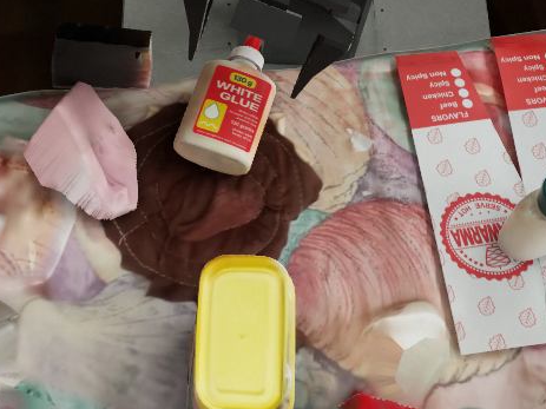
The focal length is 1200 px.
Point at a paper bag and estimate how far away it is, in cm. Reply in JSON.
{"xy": [486, 320], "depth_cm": 90.2}
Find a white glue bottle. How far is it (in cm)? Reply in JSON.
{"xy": [232, 94], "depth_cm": 95.4}
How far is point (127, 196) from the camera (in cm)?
93.7
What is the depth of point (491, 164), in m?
0.968
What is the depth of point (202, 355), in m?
0.797
